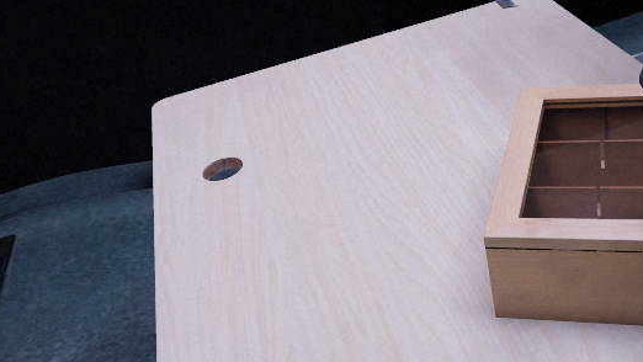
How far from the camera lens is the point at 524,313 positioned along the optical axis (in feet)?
1.996

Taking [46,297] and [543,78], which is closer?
[543,78]

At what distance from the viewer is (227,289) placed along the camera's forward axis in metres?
0.737

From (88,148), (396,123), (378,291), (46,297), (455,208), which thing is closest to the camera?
(378,291)

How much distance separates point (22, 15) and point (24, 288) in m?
0.652

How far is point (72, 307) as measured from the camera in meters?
1.827

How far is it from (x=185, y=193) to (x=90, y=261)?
115.9 centimetres

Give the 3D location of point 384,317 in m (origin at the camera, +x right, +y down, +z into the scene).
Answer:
(0.054, 0.116, 0.654)

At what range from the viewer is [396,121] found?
925 mm

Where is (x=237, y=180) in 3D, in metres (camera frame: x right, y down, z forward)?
(-0.096, -0.001, 0.898)

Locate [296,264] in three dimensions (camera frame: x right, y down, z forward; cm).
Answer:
(-2.4, 8.0, 74.4)

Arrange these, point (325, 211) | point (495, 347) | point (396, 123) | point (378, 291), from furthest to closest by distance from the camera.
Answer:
point (396, 123), point (325, 211), point (378, 291), point (495, 347)

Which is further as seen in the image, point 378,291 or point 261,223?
point 261,223

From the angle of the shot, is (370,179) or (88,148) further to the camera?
(88,148)

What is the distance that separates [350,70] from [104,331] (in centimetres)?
96.3

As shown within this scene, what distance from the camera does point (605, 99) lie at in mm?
698

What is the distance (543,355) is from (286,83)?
61.4 cm

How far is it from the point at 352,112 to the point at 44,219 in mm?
1472

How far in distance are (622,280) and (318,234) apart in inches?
12.39

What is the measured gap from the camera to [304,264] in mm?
740

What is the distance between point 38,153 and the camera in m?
2.040

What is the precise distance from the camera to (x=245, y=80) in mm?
1121

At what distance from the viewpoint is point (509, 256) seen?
579 millimetres
